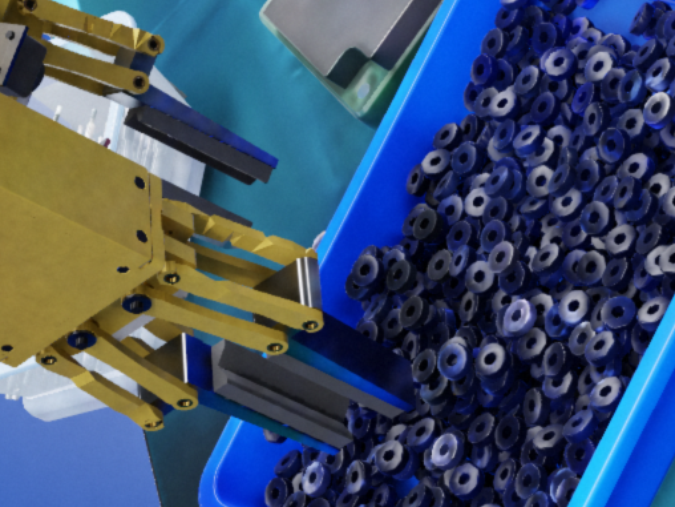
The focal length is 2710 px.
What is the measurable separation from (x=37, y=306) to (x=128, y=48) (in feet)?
0.87

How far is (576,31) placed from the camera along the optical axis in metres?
1.18

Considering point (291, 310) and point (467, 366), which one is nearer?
point (291, 310)

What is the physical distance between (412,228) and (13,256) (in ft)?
0.94

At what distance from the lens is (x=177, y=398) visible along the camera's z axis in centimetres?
101.1

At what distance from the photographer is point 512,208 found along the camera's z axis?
1.13 metres

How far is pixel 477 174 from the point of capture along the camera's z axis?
1162 mm

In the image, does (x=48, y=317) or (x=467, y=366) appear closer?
(x=48, y=317)

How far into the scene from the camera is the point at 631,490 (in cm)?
102.4

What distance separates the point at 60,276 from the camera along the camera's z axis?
3.063 ft

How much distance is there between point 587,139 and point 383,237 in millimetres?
119

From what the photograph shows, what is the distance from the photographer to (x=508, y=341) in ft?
3.63

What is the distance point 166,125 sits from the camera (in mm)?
1201

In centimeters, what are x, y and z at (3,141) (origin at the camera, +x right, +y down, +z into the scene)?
(-11.0, -3.7, 90.2)

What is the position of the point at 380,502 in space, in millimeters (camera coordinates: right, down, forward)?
(18, 103, 1120)

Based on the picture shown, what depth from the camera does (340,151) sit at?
1279 millimetres

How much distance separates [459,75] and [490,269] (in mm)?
124

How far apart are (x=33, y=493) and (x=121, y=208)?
1858 mm

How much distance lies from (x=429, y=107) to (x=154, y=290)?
0.879 feet

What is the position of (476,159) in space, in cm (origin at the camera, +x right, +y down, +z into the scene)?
(6.0, -4.1, 116.1)
